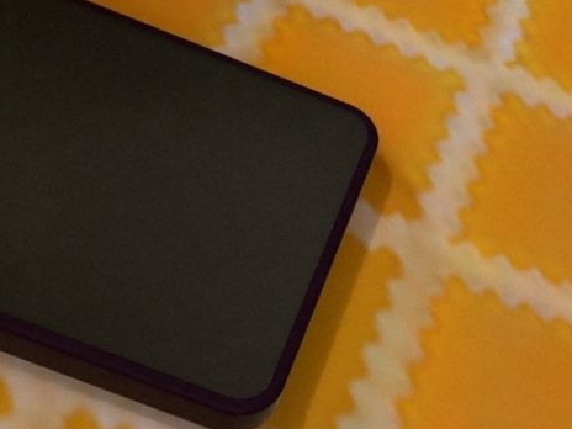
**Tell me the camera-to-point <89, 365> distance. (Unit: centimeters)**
22.4 cm

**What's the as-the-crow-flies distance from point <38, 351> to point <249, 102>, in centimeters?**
7.0 cm

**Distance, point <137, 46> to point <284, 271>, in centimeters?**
6.2 cm

